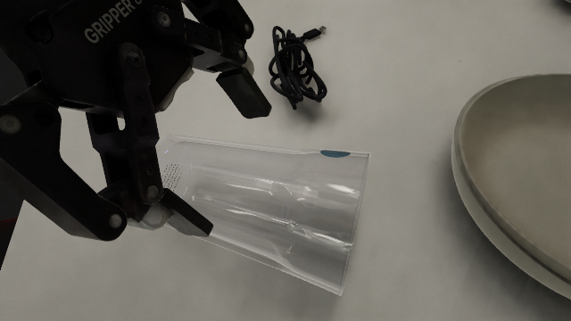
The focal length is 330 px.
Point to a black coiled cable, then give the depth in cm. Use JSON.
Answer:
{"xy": [285, 55], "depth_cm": 39.2}

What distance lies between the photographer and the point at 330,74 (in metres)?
0.378

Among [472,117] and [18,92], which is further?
[18,92]

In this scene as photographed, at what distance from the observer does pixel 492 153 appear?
0.297 meters

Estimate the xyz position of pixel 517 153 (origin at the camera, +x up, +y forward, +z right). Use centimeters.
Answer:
(0.6, 29.6, 20.8)

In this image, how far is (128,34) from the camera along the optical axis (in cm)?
13.9

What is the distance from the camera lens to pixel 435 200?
28.1 centimetres

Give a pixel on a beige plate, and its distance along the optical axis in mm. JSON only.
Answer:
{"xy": [483, 218], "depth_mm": 230}

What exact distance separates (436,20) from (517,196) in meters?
0.278

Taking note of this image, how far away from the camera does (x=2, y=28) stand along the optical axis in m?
0.108

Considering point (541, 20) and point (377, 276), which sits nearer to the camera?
point (377, 276)

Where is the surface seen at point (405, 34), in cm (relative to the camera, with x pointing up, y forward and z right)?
(16.2, 42.3, 15.4)

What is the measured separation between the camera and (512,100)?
31.3cm

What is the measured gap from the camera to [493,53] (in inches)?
15.68

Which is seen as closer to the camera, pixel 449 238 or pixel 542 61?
pixel 449 238

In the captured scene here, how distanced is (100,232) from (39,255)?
187 mm

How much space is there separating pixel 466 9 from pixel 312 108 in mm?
290

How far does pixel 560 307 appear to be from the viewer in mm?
230

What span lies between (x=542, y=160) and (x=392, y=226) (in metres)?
0.149
